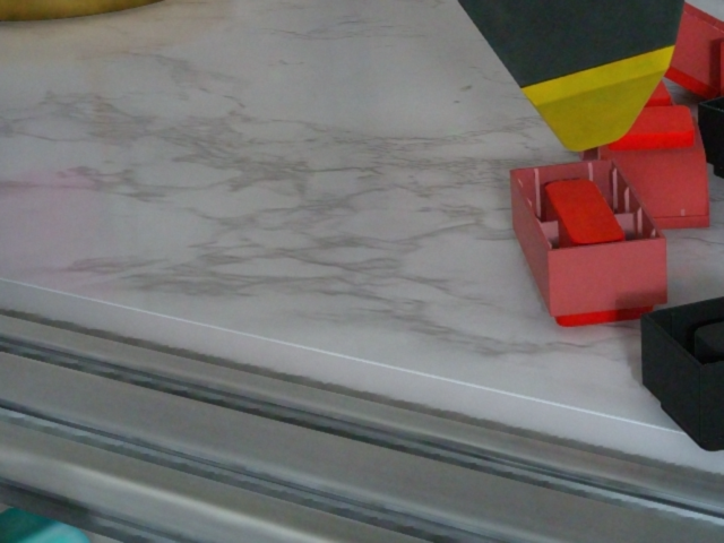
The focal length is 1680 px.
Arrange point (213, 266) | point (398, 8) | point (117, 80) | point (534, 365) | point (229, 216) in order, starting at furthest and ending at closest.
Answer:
point (398, 8) → point (117, 80) → point (229, 216) → point (213, 266) → point (534, 365)

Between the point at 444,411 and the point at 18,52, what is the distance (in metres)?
0.391

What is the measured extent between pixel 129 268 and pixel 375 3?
0.991ft

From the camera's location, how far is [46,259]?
525 mm

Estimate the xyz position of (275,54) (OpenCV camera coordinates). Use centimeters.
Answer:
(-3.7, -9.2, 71.4)

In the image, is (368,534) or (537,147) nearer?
(368,534)

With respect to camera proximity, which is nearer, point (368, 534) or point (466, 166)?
point (368, 534)

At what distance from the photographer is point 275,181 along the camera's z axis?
572mm

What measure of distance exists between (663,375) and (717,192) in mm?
150

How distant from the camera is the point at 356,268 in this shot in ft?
1.631

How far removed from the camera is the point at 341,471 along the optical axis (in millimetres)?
392

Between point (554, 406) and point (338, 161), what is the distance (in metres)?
0.196

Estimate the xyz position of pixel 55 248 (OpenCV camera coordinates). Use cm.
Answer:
(-9.7, -0.7, 53.3)

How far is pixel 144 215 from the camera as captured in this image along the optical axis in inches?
21.78

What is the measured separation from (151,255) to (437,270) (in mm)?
93

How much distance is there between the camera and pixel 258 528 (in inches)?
14.65

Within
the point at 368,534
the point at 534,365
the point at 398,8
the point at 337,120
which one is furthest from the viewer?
the point at 398,8

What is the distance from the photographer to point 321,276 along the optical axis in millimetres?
494

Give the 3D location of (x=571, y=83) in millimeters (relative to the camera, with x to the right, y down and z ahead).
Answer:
(47, -42, 376)

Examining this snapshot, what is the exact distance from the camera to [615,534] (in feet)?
1.172

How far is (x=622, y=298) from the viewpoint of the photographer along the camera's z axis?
0.443 meters

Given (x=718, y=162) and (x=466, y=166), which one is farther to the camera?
(x=466, y=166)

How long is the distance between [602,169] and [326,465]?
0.488 feet
